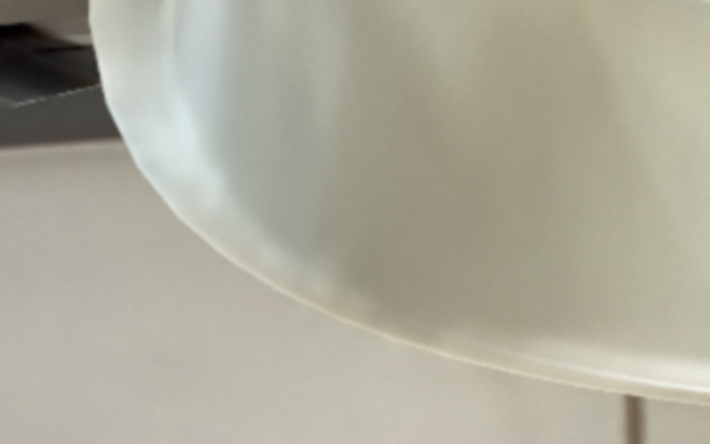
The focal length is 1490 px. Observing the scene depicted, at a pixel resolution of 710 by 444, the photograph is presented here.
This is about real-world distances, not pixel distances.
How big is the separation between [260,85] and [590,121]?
0.09 metres

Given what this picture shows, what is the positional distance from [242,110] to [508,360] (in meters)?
0.08

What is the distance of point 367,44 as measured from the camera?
171 millimetres

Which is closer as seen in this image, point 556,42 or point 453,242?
point 453,242

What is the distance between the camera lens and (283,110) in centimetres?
14.8

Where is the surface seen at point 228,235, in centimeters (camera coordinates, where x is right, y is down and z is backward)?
(-1.2, 0.1, -14.0)

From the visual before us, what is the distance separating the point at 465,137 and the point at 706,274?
2.31 inches

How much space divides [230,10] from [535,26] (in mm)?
90

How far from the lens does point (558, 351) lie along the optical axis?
211 millimetres

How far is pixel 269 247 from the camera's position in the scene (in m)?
0.15

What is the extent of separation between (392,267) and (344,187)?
0.02 meters

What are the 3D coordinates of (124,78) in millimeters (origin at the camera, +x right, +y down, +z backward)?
(-16, -10, -101)

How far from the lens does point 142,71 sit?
100 millimetres

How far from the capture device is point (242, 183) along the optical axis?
0.14 meters

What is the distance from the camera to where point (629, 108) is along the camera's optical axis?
0.23 meters

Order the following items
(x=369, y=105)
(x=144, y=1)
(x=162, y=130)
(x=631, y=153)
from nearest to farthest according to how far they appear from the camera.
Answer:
(x=144, y=1), (x=162, y=130), (x=369, y=105), (x=631, y=153)

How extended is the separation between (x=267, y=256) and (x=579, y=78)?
0.275 ft

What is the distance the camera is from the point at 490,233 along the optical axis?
0.20 meters

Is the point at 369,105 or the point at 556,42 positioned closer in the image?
the point at 369,105

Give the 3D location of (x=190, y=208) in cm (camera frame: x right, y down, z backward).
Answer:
(-1.5, -0.1, -13.2)

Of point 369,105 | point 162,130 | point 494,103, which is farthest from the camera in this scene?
point 494,103

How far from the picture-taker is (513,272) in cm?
20.4

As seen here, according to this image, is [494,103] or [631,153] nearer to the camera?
[494,103]
